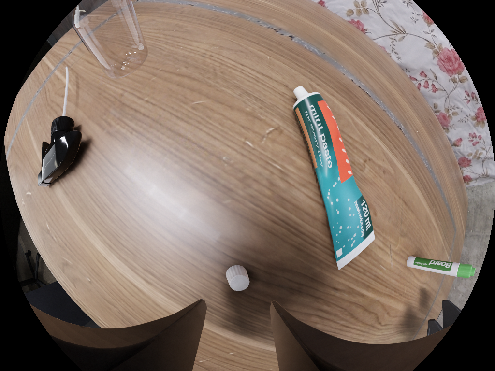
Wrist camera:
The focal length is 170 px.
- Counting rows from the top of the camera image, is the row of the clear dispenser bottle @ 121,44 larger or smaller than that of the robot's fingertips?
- smaller
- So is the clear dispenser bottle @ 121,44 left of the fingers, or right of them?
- left
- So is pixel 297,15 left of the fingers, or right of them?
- right
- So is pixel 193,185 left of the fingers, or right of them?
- left
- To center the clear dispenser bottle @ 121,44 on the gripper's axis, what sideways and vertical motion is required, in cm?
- left 11.5 cm; up 20.4 cm
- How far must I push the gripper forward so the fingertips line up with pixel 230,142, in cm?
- 8.6 cm
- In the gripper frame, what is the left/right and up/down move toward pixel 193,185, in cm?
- left 3.8 cm; up 6.1 cm
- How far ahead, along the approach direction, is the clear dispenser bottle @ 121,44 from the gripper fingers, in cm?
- 7.0 cm
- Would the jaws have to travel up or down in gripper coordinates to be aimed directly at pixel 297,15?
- up
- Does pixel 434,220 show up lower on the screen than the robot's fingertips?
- no
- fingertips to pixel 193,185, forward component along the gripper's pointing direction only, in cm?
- 6.5 cm
